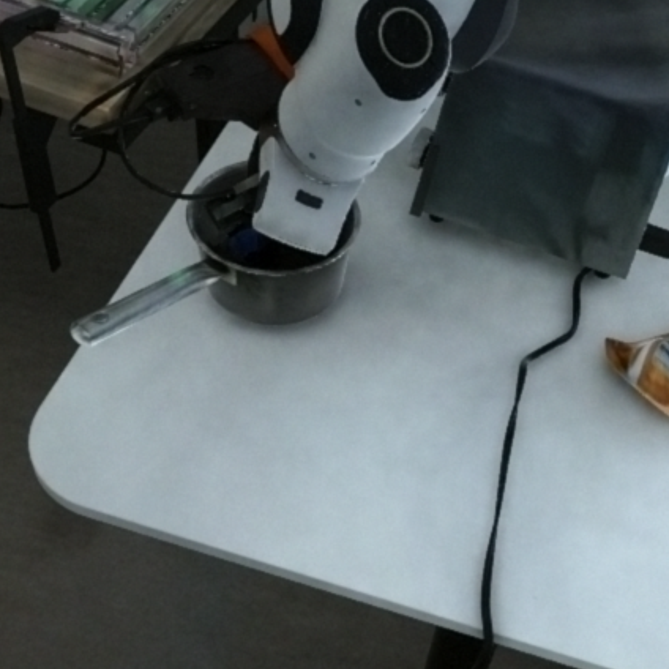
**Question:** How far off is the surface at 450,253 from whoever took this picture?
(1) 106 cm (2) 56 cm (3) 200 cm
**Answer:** 1

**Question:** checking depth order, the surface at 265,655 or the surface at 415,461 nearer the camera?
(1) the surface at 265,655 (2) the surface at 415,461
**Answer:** 2

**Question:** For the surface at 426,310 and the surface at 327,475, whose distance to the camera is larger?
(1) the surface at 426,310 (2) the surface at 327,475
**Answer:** 1

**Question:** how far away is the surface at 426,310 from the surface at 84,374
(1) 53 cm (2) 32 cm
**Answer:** 2

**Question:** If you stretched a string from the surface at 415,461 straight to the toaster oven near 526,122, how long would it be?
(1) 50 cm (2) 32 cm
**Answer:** 2

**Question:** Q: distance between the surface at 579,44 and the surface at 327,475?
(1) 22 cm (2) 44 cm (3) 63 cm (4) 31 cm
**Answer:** 2

